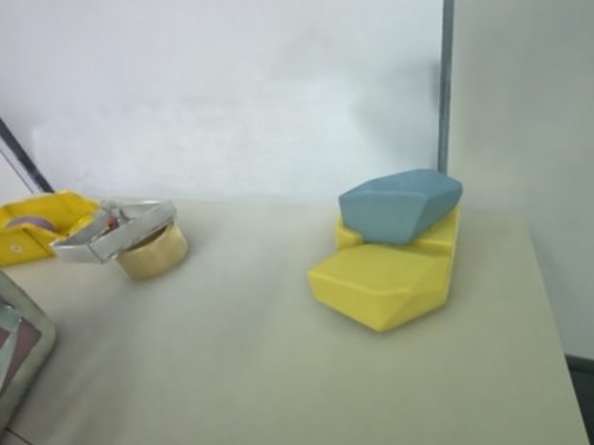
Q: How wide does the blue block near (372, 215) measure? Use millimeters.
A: 69
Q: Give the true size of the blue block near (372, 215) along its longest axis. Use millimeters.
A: 125
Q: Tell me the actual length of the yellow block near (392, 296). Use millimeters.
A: 130
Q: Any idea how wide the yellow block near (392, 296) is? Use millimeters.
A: 83
